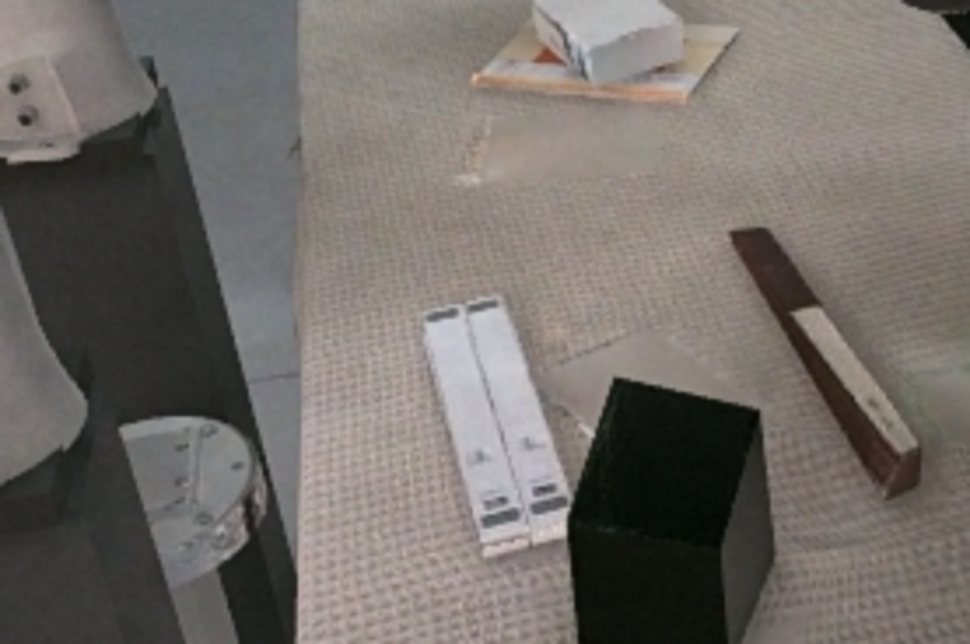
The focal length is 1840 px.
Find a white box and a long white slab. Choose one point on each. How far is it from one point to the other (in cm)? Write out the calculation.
White box: at (604, 43), depth ≈ 160.0 cm
Long white slab: at (506, 446), depth ≈ 116.3 cm
Offset in the image plane ≈ 29.4 cm
Depth offset = 160.0 - 116.3 = 43.7 cm
Total distance = sqrt(offset in the image plane^2 + depth offset^2) = sqrt(29.4^2 + 43.7^2) = 52.7 cm
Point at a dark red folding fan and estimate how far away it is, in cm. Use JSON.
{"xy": [779, 281], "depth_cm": 130.2}
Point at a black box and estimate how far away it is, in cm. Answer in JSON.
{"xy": [656, 453], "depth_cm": 100.1}
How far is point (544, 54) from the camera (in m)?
1.687
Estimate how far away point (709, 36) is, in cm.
168.6
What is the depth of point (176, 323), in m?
1.698
